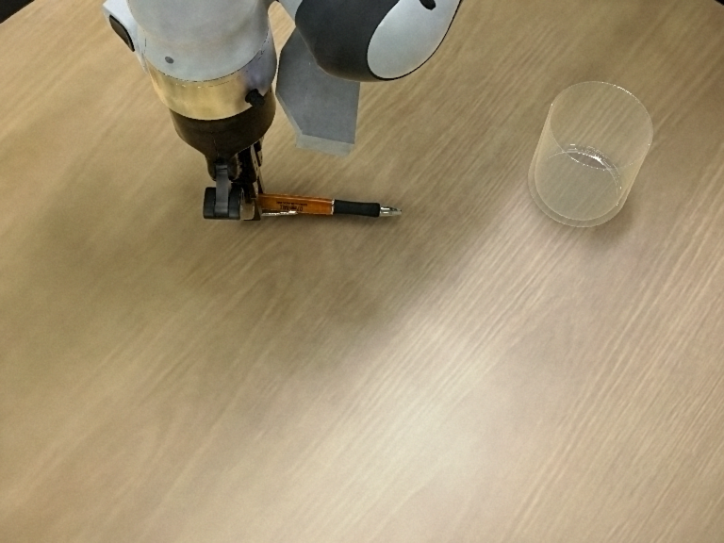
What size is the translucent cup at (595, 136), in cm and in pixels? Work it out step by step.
True size: about 11.5 cm
Endpoints: (557, 221), (618, 86)
Size in the image = sqrt((618 - 557)^2 + (221 - 86)^2) = 148 px
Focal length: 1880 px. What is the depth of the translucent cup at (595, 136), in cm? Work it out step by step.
Distance = focal length * true size / size in the image = 1880 * 11.5 / 148 = 146.1 cm
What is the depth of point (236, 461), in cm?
135.1
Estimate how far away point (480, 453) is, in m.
1.376
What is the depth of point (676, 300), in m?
1.459
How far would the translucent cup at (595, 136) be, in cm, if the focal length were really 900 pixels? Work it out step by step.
Distance = focal length * true size / size in the image = 900 * 11.5 / 148 = 69.9 cm
